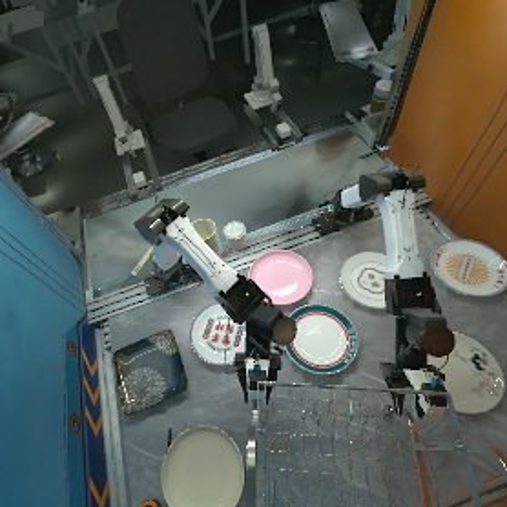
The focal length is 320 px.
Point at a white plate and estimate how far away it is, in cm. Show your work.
Pixel: (316, 347)
Opposite edges: (320, 305), (320, 373)
Apparent size = 373 - 305 = 68 px
True size: about 19.3 cm
Distance = focal length * true size / apparent size = 320 * 19.3 / 68 = 90.8 cm
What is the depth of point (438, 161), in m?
1.01
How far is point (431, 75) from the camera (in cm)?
91.7
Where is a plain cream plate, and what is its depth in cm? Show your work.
Pixel: (190, 478)
Opposite edges: (160, 475), (243, 475)
Apparent size = 243 - 160 = 83 px
True size: about 20.0 cm
Distance = focal length * true size / apparent size = 320 * 20.0 / 83 = 77.1 cm
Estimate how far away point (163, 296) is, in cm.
105.2
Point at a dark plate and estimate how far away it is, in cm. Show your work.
Pixel: (137, 382)
Opposite edges: (116, 382), (182, 360)
Apparent size = sqrt((182 - 116)^2 + (382 - 360)^2) = 70 px
True size: about 19.5 cm
Distance = focal length * true size / apparent size = 320 * 19.5 / 70 = 89.1 cm
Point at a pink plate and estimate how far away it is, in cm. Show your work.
Pixel: (270, 276)
Opposite edges: (262, 255), (304, 296)
Apparent size = sqrt((304 - 262)^2 + (296 - 255)^2) = 59 px
True size: about 19.3 cm
Distance = focal length * true size / apparent size = 320 * 19.3 / 59 = 104.7 cm
